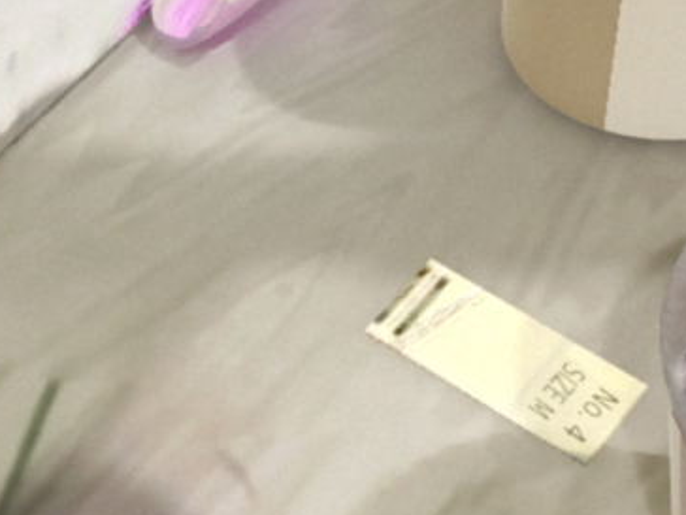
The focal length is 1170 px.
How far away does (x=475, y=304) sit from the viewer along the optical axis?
0.427 m

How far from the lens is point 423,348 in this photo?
1.372ft

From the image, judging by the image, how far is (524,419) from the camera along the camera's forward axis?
39.6 centimetres

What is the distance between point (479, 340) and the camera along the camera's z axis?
0.418 metres

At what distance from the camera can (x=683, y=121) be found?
455 mm

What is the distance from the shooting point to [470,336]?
419 mm

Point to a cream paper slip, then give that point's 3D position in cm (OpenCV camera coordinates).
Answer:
(526, 383), at (6.4, 4.4, 40.5)

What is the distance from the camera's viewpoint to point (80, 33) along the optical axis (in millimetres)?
510
